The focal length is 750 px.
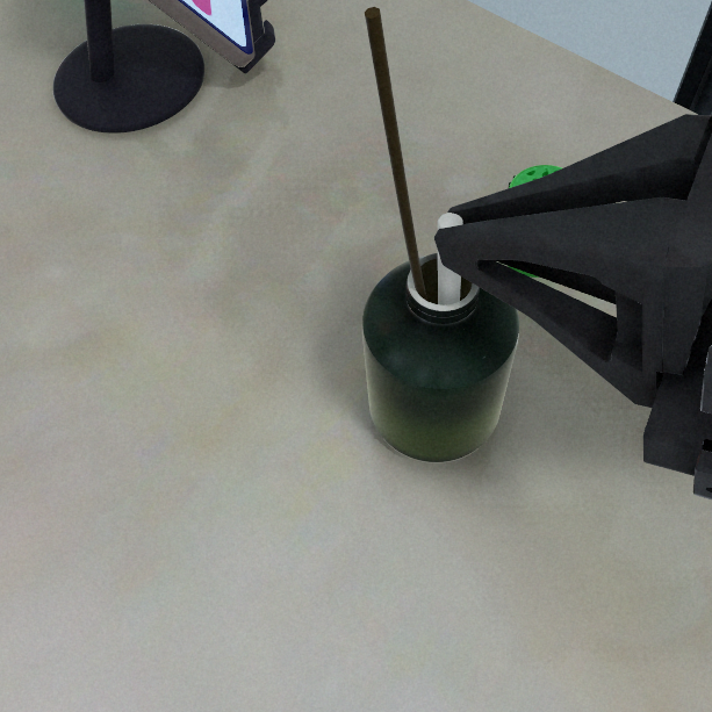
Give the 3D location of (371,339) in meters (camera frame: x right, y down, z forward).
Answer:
(0.006, -0.006, 0.285)

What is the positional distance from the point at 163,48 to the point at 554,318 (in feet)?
1.22

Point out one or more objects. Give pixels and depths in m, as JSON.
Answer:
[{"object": "long dark brown rod", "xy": [374, 44], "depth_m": 0.170}, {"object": "black phone stand", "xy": [135, 76], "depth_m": 0.477}]

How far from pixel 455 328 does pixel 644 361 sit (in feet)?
0.27

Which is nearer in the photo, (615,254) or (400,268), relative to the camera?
(615,254)

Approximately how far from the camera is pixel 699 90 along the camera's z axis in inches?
27.48

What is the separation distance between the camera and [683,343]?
191 mm

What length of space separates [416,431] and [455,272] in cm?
9.0

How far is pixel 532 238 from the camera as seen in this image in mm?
204

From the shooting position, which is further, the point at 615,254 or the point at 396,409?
the point at 396,409

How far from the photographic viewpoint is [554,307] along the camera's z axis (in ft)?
0.75

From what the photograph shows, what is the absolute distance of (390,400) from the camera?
0.983 ft

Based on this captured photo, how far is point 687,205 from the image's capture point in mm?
178

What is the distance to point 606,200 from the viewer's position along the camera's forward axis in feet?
0.68

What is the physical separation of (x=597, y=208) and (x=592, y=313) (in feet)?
0.14

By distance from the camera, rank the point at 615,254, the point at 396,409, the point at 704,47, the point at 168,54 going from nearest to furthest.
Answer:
the point at 615,254
the point at 396,409
the point at 168,54
the point at 704,47

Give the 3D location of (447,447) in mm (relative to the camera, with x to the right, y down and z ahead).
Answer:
(39, 39, 323)

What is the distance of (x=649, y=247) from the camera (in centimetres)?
17.4
